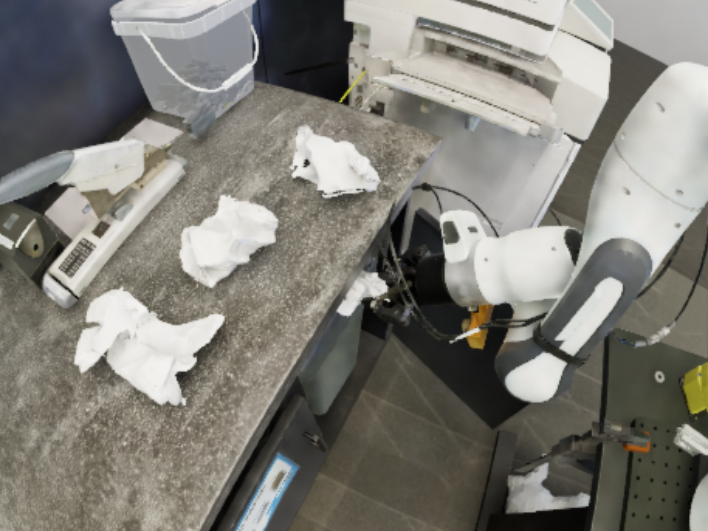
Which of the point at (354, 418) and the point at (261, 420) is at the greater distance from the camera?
The point at (354, 418).

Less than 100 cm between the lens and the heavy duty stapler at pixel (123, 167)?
Yep.

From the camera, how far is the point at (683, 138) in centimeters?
Around 24.0 cm.

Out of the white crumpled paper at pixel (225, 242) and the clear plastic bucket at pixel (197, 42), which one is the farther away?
The clear plastic bucket.

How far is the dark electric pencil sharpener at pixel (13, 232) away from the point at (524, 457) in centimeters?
Around 143.9 cm.

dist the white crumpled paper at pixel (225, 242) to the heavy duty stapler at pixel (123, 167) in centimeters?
Around 23.3 cm.

